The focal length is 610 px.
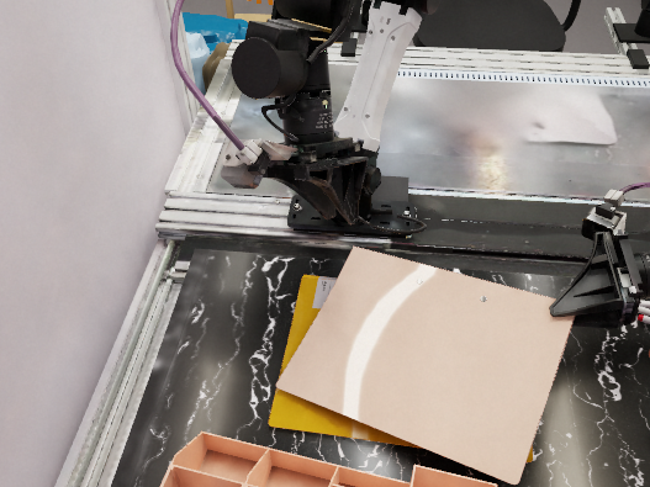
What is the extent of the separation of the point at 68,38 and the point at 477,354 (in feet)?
2.057

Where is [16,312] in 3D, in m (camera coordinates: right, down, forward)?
(-0.338, 0.076, 0.664)

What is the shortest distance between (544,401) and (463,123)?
2.060 ft

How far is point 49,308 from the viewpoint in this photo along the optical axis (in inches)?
28.85

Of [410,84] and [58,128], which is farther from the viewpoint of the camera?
[410,84]

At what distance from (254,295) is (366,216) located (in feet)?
0.712

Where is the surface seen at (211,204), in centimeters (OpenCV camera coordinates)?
(-19.1, -6.6, 102.4)

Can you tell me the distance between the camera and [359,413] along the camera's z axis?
2.374 ft

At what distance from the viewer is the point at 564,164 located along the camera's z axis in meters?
1.078

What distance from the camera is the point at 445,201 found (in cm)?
101.2

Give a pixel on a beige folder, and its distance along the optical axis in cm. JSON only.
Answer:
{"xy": [417, 338], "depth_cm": 77.5}

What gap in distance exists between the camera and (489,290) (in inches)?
30.93

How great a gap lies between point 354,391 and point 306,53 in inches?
15.65

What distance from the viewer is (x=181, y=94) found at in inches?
44.22

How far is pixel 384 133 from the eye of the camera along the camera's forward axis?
3.770ft

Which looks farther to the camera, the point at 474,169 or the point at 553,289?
the point at 474,169

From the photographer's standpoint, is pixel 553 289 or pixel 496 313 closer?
pixel 496 313

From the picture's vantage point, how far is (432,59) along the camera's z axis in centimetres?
132.8
